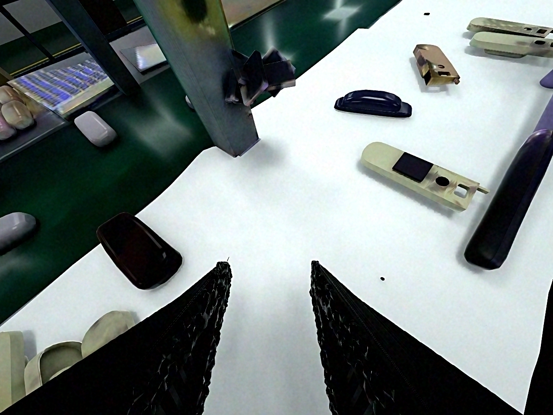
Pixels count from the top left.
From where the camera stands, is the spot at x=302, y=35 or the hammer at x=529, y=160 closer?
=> Looks like the hammer at x=529, y=160.
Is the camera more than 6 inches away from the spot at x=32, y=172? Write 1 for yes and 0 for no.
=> 1
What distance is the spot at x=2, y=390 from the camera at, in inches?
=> 4.8 inches, roughly.
